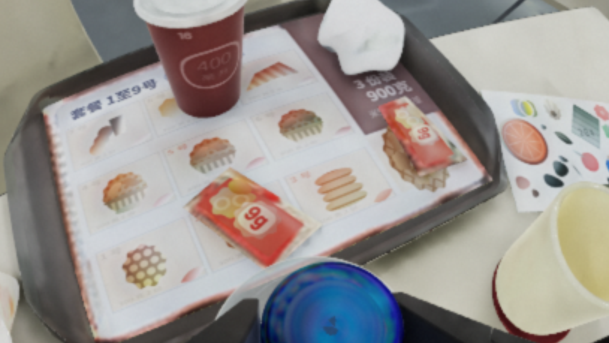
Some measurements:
Prompt: The white crumpled napkin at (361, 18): how far in front of the fingers, along the direction the hand points? Tell me briefly.
Response: About 34.6 cm, forward only.

Prompt: is it lined up with the small red packet at (265, 216) within 2 cm or not
Response: no

Prompt: What's the straight-line gap from fingertip to the pale yellow cup at (600, 264)? Tell me briefly.
Response: About 29.4 cm.

Prompt: Need the vertical delta between the gripper's pointing axis and the printed tray liner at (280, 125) in tool coordinates. Tell me briefly.
Response: A correction of 3.3 cm up.

Prompt: I need the approach-axis distance from the fingertips to the red paper cup at (217, 62). Tell me briefly.
Response: 25.0 cm or so.

